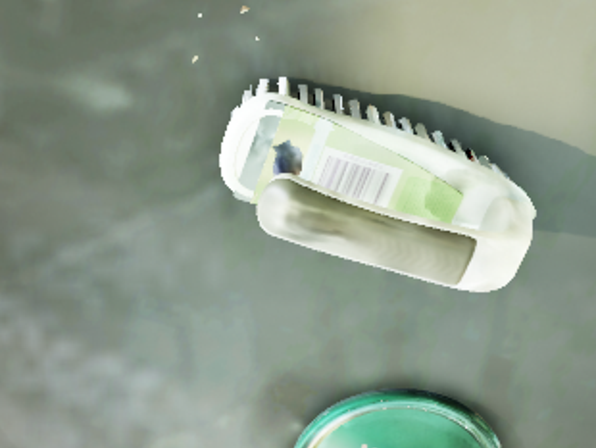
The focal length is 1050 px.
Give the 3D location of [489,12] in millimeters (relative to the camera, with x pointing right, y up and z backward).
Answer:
(63, 70, -347)

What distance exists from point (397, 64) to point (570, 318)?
0.125 metres

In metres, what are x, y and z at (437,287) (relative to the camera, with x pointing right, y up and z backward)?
(0.052, -0.023, -0.401)

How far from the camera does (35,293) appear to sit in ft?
1.316

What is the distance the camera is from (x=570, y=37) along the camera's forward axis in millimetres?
352

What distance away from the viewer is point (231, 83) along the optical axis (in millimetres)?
358

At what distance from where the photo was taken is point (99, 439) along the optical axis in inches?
17.23

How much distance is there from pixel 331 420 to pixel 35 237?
0.138 m

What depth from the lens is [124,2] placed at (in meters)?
0.343

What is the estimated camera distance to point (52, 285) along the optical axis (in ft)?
1.311

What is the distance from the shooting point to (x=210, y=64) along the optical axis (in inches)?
13.97

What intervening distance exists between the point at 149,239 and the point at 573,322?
16.4cm

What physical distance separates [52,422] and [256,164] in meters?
0.161

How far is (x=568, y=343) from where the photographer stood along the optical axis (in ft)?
1.360

